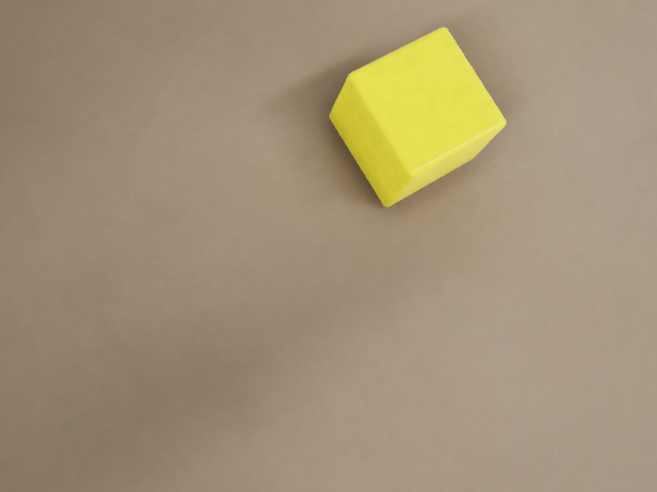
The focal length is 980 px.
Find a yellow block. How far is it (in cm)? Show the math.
Pixel: (427, 83)
Edges: (351, 152), (477, 75)
Apparent size = sqrt((477 - 351)**2 + (152 - 75)**2) = 148 px
Actual size ~ 6.6 cm
Depth = focal length * actual size / apparent size = 980 * 6.6 / 148 = 43.7 cm
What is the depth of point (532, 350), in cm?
43.7
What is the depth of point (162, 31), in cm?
43.1
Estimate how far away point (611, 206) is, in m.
0.47
